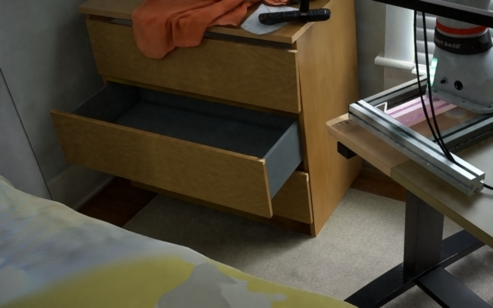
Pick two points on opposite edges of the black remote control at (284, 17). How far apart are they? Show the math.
Actual size: about 12.1 cm
Opposite edges: (258, 19), (299, 16)
Apparent size = sqrt((299 - 258)^2 + (19 - 16)^2) = 41 px
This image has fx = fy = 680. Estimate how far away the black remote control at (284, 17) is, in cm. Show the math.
Depth = focal length * actual size / apparent size = 680 * 12.1 / 41 = 200.7 cm
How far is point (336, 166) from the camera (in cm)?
244.8
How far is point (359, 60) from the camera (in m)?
2.479
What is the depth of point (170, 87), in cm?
231.7
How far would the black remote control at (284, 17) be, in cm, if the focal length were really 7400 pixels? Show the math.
Depth = focal length * actual size / apparent size = 7400 * 12.1 / 41 = 2183.9 cm
